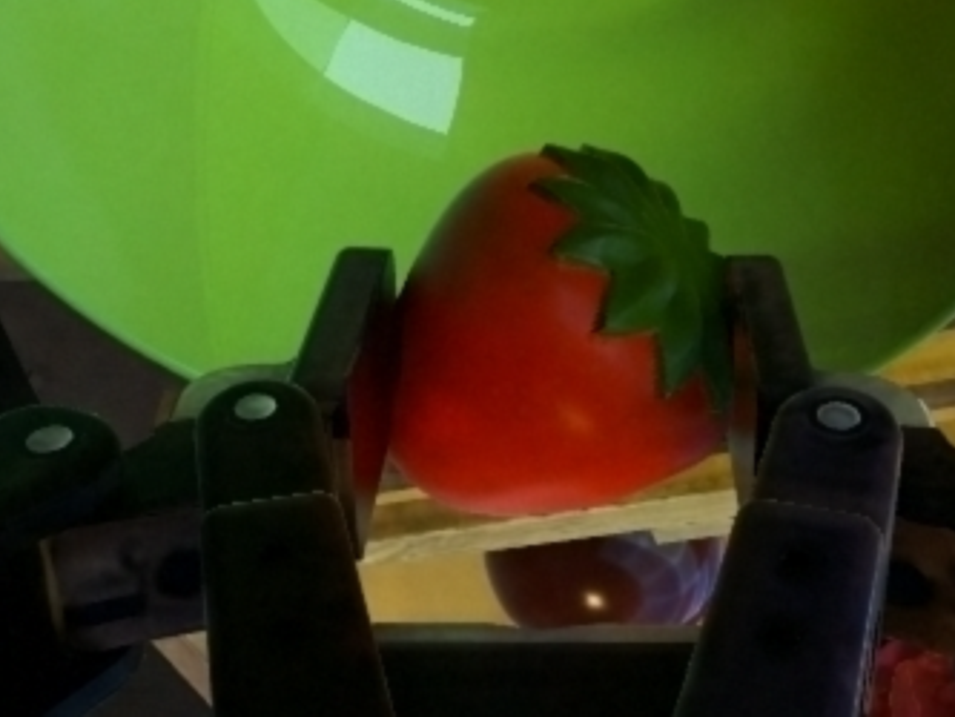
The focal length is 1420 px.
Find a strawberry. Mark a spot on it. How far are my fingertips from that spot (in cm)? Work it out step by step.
Where the fingertips would meet: pixel (560, 321), depth ≈ 18.6 cm
Strawberry: pixel (552, 316), depth ≈ 15.6 cm
Ahead = object depth - fingertip depth = 15.6 - 18.6 = -3.0 cm
Right of the fingertips ≈ 0.0 cm
Down from the fingertips ≈ -0.3 cm
Distance = √(ahead² + right² + down²) = √((-3.0)² + 0.0² + (-0.3)²) = 3.0 cm
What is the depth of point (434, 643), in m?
0.11
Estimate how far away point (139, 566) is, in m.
0.13
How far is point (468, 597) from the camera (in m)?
0.39
